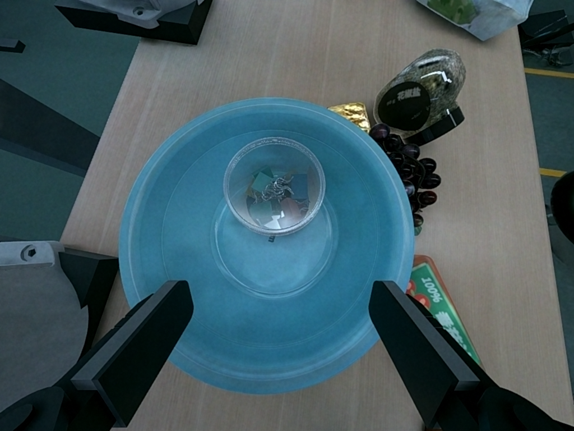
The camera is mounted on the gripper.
If I want the jaws centered on the spot at pixel [328, 175] vertically in the wrist view, how far up or down do I go? -> The tool-frame vertical offset from the gripper line to the spot at pixel [328, 175] comes out to 4.2 cm up.
Per the end effector's camera, does it need to go up or down to point at the spot at pixel [192, 417]? -> In the wrist camera image, pointing straight at the spot at pixel [192, 417] requires the gripper to move down.
Which way is the spot at pixel [192, 417] from the gripper, left or right? -> In the photo, the spot at pixel [192, 417] is found to the left of the gripper.
how far do my fingers have to go to hit the spot at pixel [289, 413], each way -> The TCP reaches the spot at pixel [289, 413] after a tool-frame translation of 0.6 cm to the right, 19.3 cm down and 2.9 cm forward.
